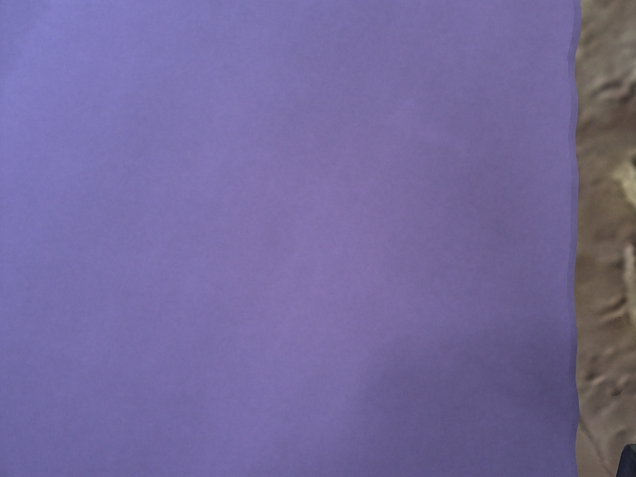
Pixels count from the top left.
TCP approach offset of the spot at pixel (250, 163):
2.0 cm
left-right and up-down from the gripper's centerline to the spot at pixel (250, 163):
left 0.6 cm, then up 4.4 cm
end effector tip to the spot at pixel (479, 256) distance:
4.5 cm
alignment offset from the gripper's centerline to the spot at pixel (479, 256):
right 2.9 cm, then up 3.0 cm
